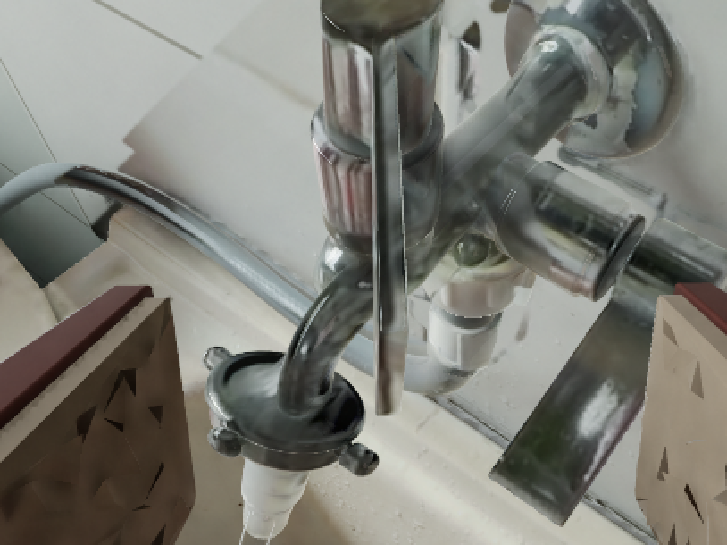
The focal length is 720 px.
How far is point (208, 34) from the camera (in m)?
0.283
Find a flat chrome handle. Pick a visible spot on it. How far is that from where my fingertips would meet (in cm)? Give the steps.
Where the fingertips would meet: pixel (416, 400), depth: about 7.1 cm
Flat chrome handle: pixel (579, 411), depth: about 14.2 cm
Ahead = object depth - fingertip depth = 14.2 - 7.1 = 7.1 cm
Right of the fingertips: about 3.1 cm
Down from the fingertips: about 1.0 cm
Total distance = sqrt(ahead^2 + right^2 + down^2) = sqrt(7.1^2 + 3.1^2 + 1.0^2) = 7.8 cm
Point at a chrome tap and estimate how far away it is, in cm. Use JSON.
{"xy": [567, 72], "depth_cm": 16.8}
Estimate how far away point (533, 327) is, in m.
0.278
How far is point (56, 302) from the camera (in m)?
0.420
